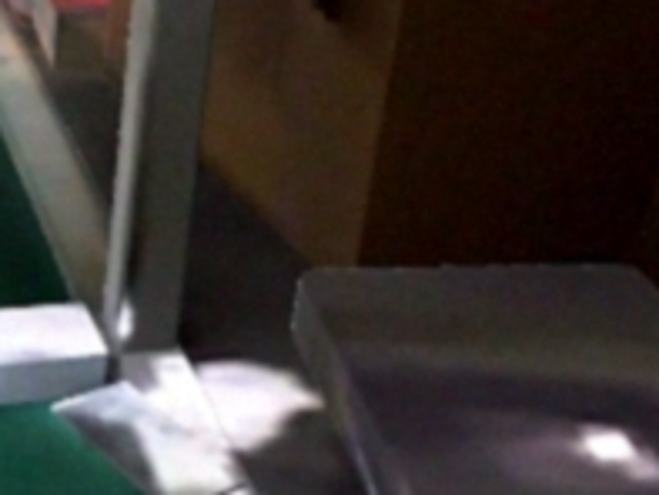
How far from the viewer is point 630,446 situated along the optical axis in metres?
0.999

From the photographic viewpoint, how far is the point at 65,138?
1.450 m

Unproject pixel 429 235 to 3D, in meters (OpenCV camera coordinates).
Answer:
(0.089, -0.010, 1.235)

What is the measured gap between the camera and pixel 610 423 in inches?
40.27

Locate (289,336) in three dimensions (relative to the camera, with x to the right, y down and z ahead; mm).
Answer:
(-31, 72, 1176)

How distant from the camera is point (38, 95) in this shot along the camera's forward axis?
1.539 metres

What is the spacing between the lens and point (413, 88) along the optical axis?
1147 mm

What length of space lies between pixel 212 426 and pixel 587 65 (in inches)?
18.51

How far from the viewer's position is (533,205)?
128.7cm

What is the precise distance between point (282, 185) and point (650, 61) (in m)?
0.358

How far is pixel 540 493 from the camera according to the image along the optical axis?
0.936 m

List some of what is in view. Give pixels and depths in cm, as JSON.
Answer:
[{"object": "small white box", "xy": [8, 346], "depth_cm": 105.2}]

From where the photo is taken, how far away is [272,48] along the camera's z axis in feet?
4.183
